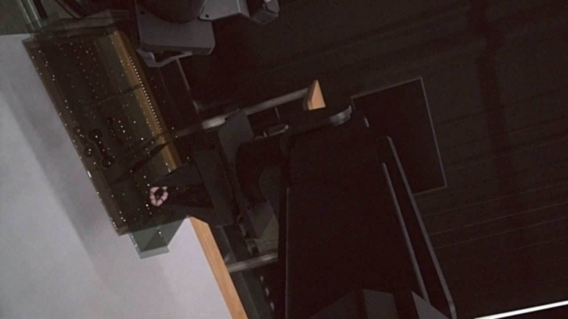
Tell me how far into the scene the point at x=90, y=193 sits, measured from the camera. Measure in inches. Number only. 18.7
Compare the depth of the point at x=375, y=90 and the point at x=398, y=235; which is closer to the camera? point at x=398, y=235
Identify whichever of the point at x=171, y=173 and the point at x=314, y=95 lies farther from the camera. point at x=314, y=95
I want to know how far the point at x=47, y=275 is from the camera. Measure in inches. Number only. 15.3
